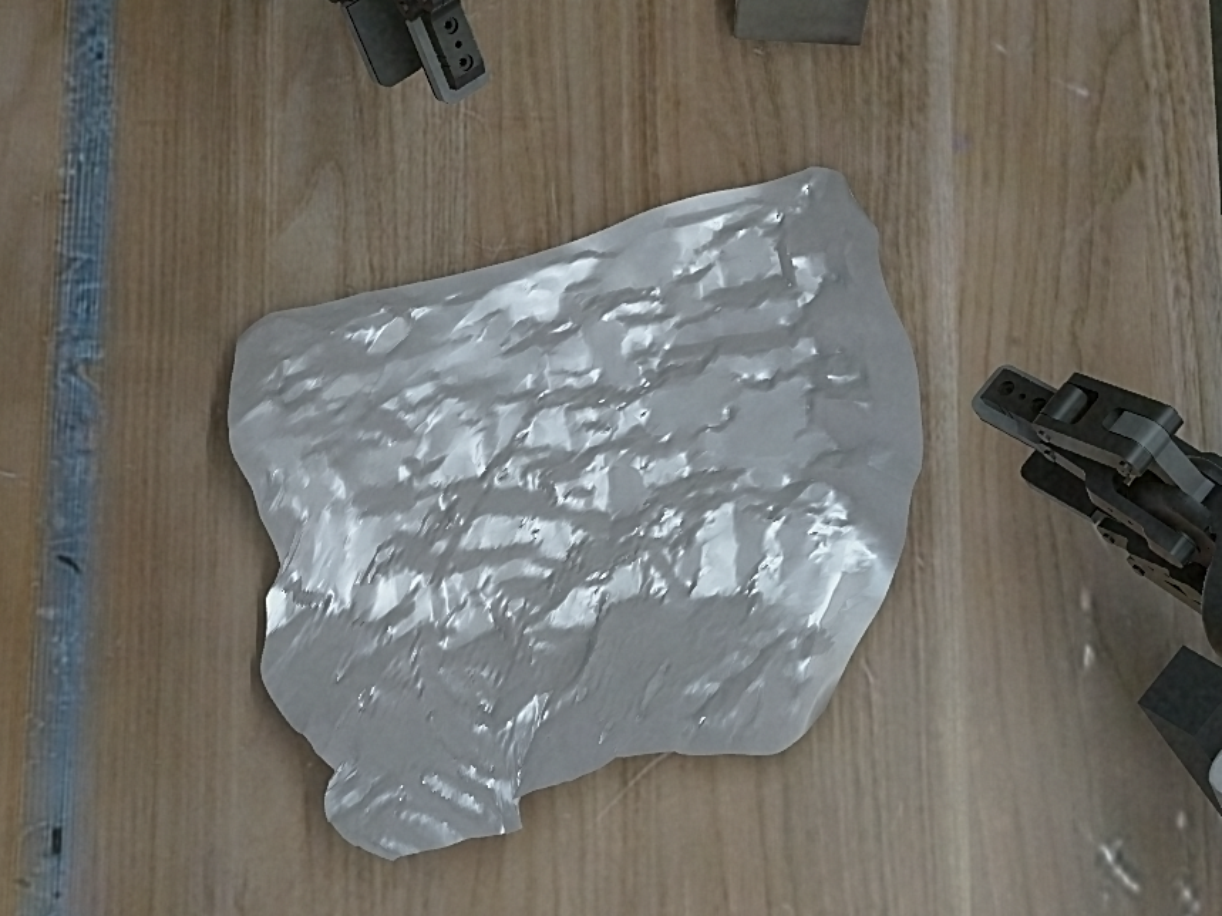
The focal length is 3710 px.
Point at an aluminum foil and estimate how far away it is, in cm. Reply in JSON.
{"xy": [689, 480], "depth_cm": 147.3}
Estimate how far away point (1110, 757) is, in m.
1.427
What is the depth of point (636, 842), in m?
1.425
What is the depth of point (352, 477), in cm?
146.4
